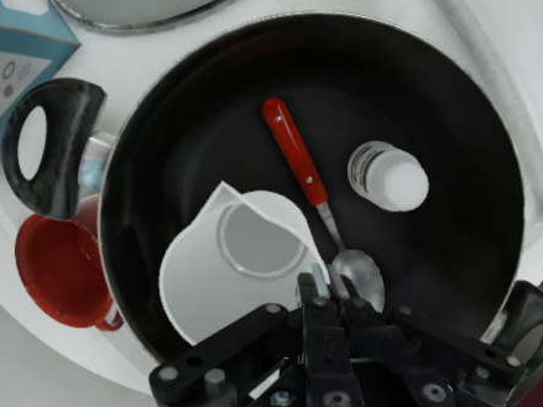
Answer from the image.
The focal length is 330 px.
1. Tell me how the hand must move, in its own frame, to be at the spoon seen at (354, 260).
4.6 centimeters to the right / 2.9 centimeters down / 9.0 centimeters forward.
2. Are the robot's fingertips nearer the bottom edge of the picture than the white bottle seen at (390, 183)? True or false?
True.
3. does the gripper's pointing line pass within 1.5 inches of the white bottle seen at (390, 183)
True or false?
False.
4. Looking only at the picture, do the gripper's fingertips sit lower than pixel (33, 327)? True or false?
False.
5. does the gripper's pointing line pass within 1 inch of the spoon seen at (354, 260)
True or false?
False.
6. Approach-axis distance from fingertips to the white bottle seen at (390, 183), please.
About 2.3 centimeters.
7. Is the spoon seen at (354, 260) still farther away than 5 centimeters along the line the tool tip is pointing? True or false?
True.
